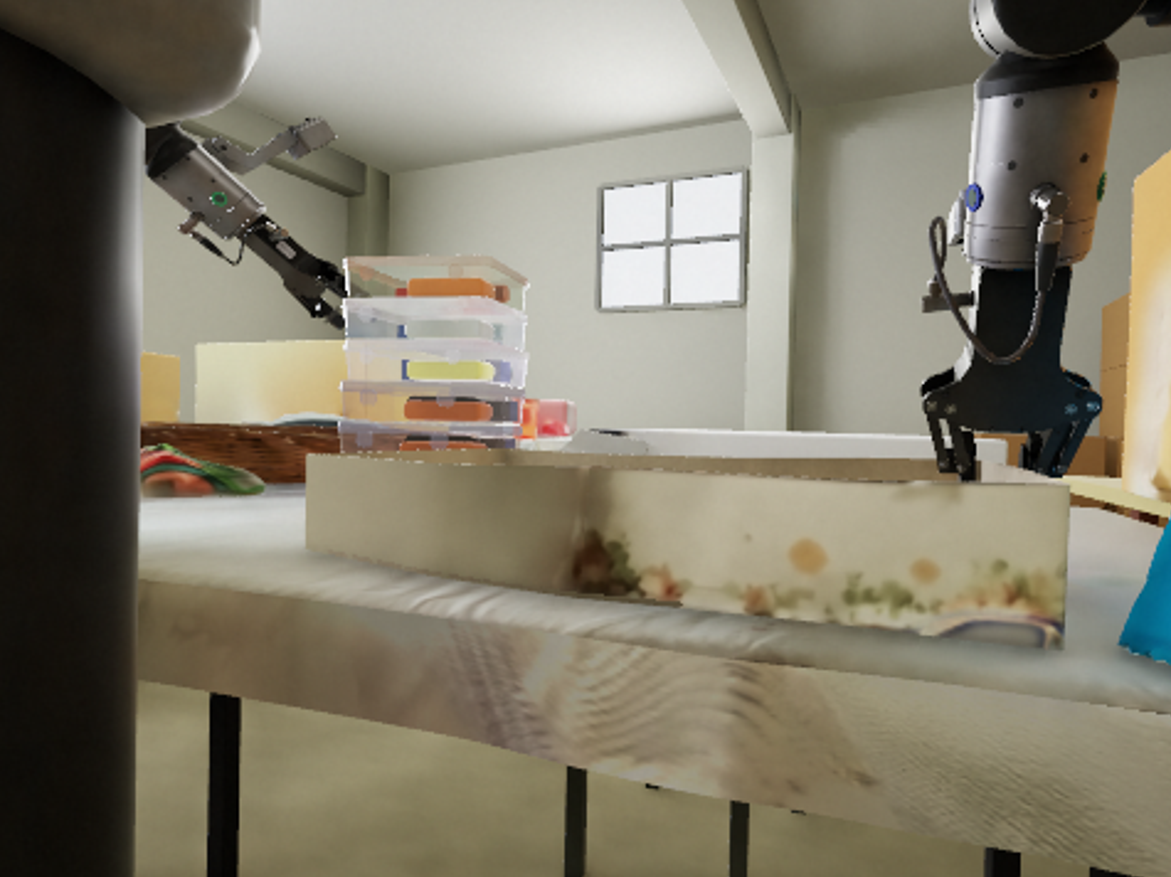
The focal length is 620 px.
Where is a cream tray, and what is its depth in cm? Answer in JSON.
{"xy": [760, 523], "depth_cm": 28.7}
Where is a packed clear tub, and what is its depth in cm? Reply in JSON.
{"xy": [501, 289], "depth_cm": 63.4}
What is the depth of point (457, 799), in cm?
126.0
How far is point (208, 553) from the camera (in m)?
0.392
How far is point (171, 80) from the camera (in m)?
0.217
